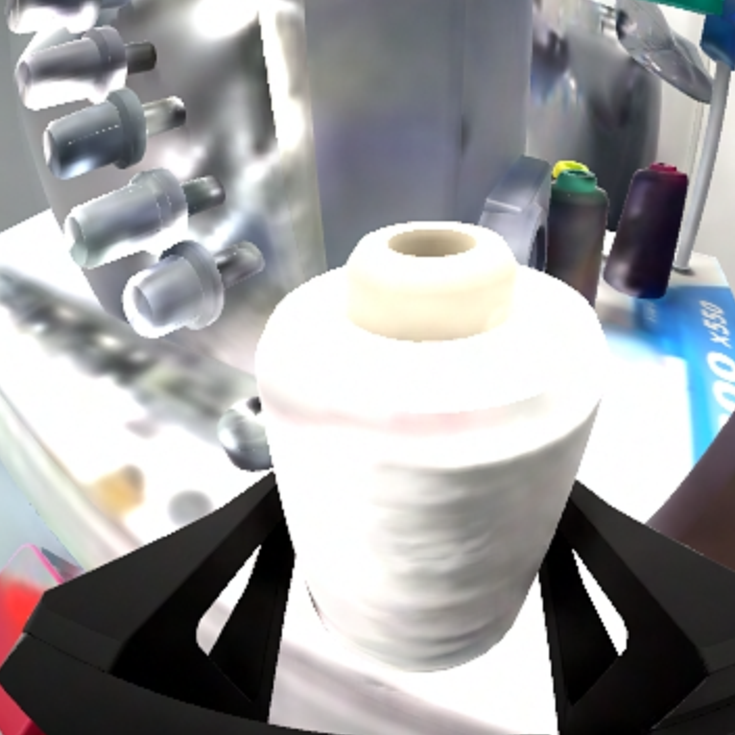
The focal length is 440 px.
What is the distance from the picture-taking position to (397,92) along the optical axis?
0.134 meters

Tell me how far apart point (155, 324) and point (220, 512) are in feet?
0.281

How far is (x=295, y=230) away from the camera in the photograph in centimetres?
17.3

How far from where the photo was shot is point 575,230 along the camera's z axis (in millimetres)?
240

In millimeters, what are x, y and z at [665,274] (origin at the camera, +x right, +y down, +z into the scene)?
(269, -80, 327)

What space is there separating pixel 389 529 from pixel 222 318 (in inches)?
7.92

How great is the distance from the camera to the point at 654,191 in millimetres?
289

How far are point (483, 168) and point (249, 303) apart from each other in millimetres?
128

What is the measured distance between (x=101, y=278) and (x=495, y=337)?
341 mm

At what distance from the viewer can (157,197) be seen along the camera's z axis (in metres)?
0.136

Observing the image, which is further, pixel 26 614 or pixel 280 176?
pixel 26 614

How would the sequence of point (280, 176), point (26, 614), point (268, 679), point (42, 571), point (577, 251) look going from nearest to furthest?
1. point (268, 679)
2. point (280, 176)
3. point (577, 251)
4. point (26, 614)
5. point (42, 571)

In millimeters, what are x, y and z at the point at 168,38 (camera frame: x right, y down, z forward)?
(-85, -126, 128)

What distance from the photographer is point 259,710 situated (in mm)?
79

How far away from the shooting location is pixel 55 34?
0.518 ft

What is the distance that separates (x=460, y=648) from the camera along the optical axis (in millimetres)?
100

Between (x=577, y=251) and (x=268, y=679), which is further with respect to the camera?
(x=577, y=251)
